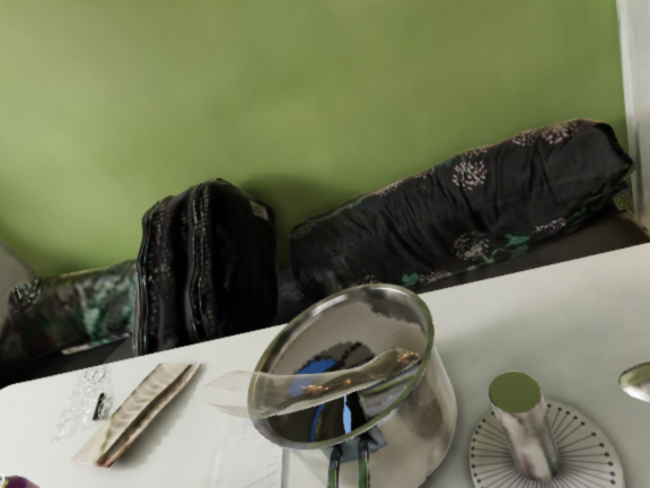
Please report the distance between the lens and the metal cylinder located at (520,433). around 0.215 m
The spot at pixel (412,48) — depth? around 0.832 m
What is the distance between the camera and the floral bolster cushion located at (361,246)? around 0.891 m
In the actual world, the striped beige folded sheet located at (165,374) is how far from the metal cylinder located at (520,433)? around 0.547 m
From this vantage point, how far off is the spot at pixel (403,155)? around 0.969 m
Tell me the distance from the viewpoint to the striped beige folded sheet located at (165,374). around 0.602 m
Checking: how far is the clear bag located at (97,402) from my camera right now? around 0.634 m
